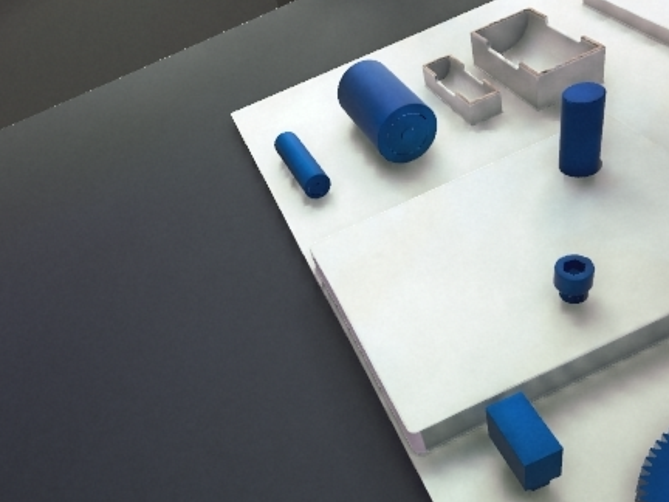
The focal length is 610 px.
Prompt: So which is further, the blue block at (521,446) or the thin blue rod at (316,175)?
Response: Probably the thin blue rod.

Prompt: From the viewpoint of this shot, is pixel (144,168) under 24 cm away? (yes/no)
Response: No

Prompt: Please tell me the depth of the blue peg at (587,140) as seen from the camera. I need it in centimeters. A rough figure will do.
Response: The depth is 25 cm.

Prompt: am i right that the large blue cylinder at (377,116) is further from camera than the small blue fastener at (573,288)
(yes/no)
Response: Yes

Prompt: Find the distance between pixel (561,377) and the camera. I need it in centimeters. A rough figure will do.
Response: I'd estimate 20 cm.

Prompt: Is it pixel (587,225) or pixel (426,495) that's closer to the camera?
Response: Should be pixel (426,495).

